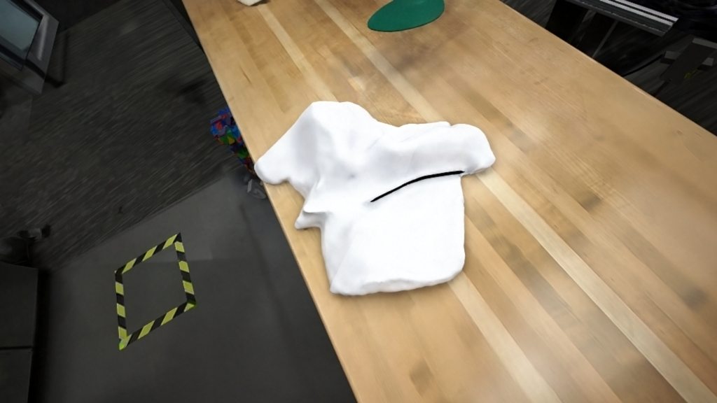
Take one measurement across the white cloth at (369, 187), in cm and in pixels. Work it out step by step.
True size ≈ 27.0 cm
Edge pixels: (349, 295), (382, 123)
Size in the image = √((382 − 349)² + (295 − 123)²) = 175 px
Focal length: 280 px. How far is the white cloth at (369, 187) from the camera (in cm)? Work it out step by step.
Distance from the camera = focal length × true size / size in the image = 280 × 27.0 / 175 = 43.2 cm
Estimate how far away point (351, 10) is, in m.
0.666
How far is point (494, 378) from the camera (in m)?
0.331
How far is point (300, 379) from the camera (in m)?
1.288
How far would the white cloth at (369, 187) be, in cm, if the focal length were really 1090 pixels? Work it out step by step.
Distance from the camera = focal length × true size / size in the image = 1090 × 27.0 / 175 = 168.2 cm
